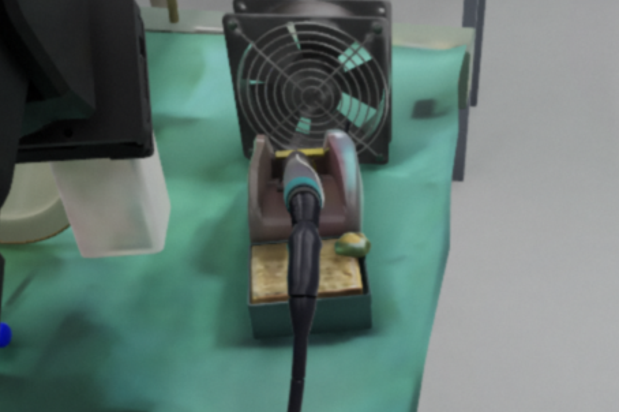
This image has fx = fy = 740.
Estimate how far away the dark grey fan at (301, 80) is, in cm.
58.7
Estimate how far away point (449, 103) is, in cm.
68.2
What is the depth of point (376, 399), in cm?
43.5
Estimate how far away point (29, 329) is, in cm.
48.4
